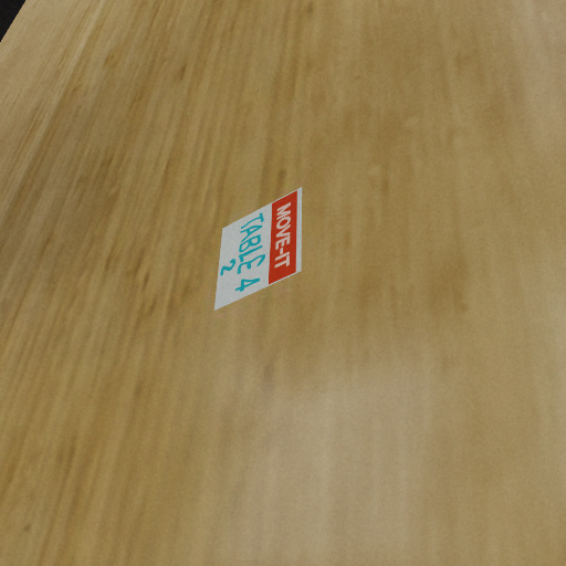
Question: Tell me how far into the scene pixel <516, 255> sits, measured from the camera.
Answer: ~266 mm

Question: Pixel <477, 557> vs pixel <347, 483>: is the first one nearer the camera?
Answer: yes

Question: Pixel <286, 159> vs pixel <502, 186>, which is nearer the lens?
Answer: pixel <502, 186>

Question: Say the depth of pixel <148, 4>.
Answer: ~656 mm

